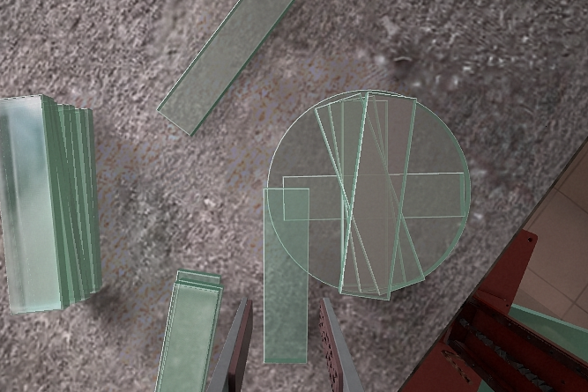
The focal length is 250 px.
Query: In the wrist camera's image, what's the vertical gap between the single glass strip at pixel 201,85 and the gripper's pointing direction?
[A] 0.15 m down [B] 0.15 m up
Result: [B] 0.15 m up
Query: whats the distance to the clear glass strip at pixel 285,311 from the gripper fingers
A rough figure will do.
Result: 0.01 m
Query: Give me the side offset to the single glass strip at pixel 201,85, measured from the fingertips.
[A] 0.06 m to the right [B] 0.06 m to the left
Result: [B] 0.06 m to the left
